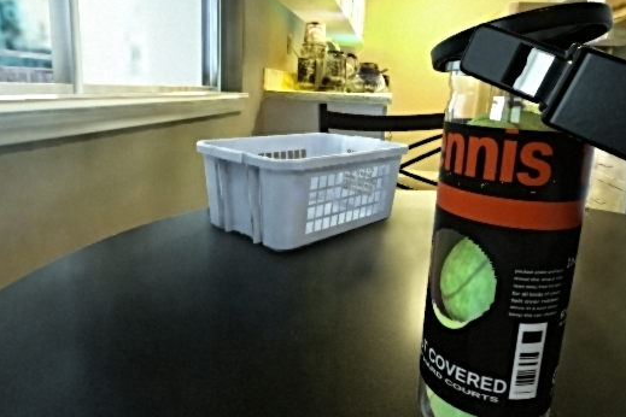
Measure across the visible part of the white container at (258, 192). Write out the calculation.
True size ≈ 27.8 cm
Edge pixels: (208, 198), (396, 185)
Apparent size = √((396 − 208)² + (198 − 185)²) = 188 px
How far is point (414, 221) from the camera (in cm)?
70.5
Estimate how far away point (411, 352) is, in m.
0.351
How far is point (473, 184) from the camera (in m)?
0.208
